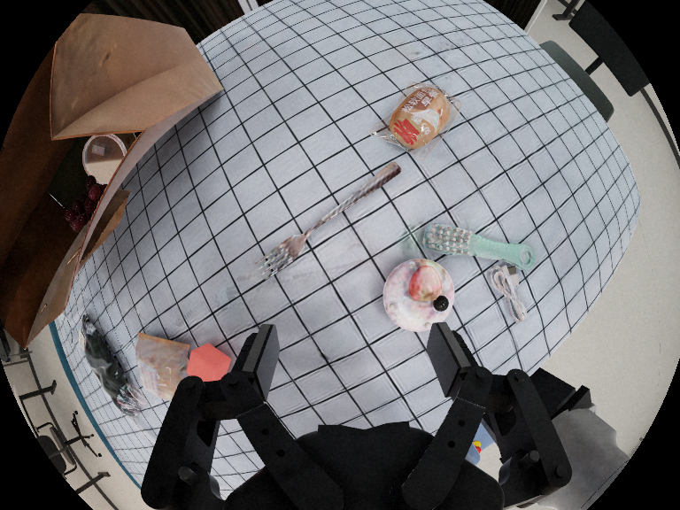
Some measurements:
Need the left-right offset of the bread roll seen at [416, 127] wrt the fingertips. [centimeters] Round it. Say it as you would aloud. -> right: seven centimetres
Find the gripper displacement, left-right and up-down in the camera view, that aligns it with the fork seen at [393, 169]. [centimeters] Round it. Say it as you would aloud. -> right: five centimetres; up: eight centimetres
to point at the mint-green bristled utensil seen at [436, 241] how must the gripper move in left right and up down
[centimeters] Round it. Say it as you would aloud. -> right: nine centimetres; up: two centimetres
Estimate the straight-line distance from the gripper tips to the coiled cord seen at [513, 295]. [centimeters] Round it. Say it as you would aloud. -> twenty centimetres
Work out how far the gripper fingertips are from the pink cake seen at [405, 299]. [centimeters] Round it. Say it as you would aloud. -> eight centimetres
L/R offset to point [280, 266] from the tips in centimeters? Round it. Say it as you would aloud. -> left: seven centimetres
In which direction and by how much should the end effector translate sideways to align with point [506, 293] in centimeters? Round it. Say it as you would aloud. -> right: seventeen centimetres
hmm, point [178, 344]... left of my hand or right? -> left
